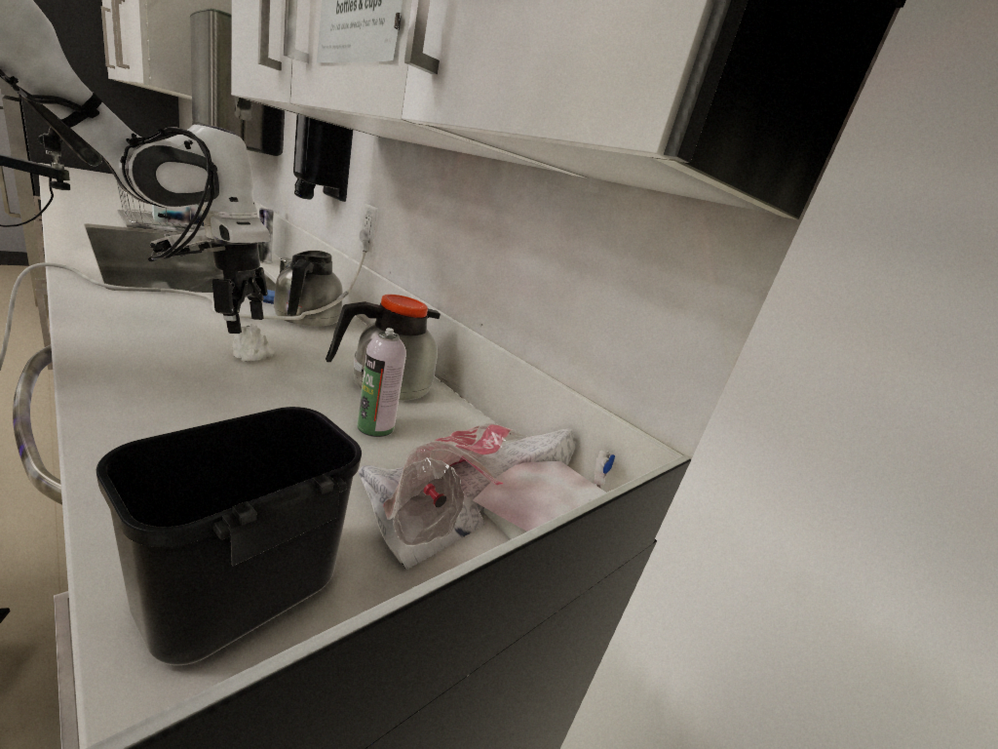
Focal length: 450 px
How much jaw opening does the spray can at pixel (387, 365) require? Answer in a sentence.
Answer: The span of the spray can at pixel (387, 365) from edge to edge is 2.4 inches.
Given the spray can at pixel (387, 365) and the steel coffee pot at pixel (302, 276), return the one farther from the camera. Answer in a sentence.
Answer: For the spray can at pixel (387, 365) versus the steel coffee pot at pixel (302, 276), the deeper object is the steel coffee pot.
I'd like the distance from the camera to the curved metal bar at pixel (23, 432). Answer in a sentence.
Answer: The z-distance from the camera to the curved metal bar at pixel (23, 432) is 27.7 inches.
How far away does the crumpled white paper at pixel (246, 340) sit from the point where this was shot? Answer in a sentence.
Answer: In camera coordinates, the crumpled white paper at pixel (246, 340) has a depth of 35.3 inches.
What's the depth to the black landfill bin at pixel (240, 558)? Answer in a sentence.
Answer: As far as I can tell, the black landfill bin at pixel (240, 558) is 13.4 inches from the camera.
how big is the spray can at pixel (387, 365) lengthwise
Answer in a sentence.
Answer: Measured along its longest side, the spray can at pixel (387, 365) is about 7.3 inches.
